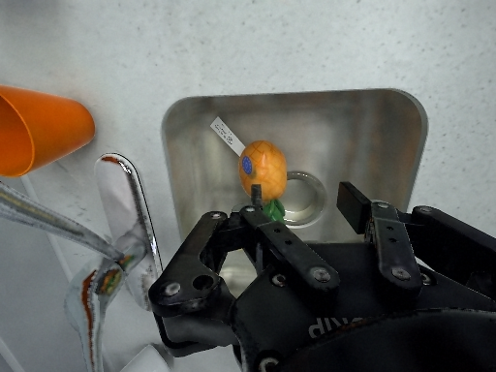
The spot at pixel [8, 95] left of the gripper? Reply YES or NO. YES
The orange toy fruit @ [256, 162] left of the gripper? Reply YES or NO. YES
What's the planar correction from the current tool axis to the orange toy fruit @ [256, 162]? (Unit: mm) 29 millimetres to the left, then 20 millimetres down
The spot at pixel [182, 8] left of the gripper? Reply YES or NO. YES
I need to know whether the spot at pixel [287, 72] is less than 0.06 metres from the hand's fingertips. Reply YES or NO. NO
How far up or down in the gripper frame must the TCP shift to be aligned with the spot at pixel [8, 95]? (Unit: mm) 70 millimetres up
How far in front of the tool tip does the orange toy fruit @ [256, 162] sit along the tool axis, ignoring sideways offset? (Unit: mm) Approx. 148 millimetres
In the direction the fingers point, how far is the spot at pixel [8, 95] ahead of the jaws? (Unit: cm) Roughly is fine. Approx. 2 centimetres
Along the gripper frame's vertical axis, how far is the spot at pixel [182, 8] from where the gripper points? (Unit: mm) 142 millimetres up
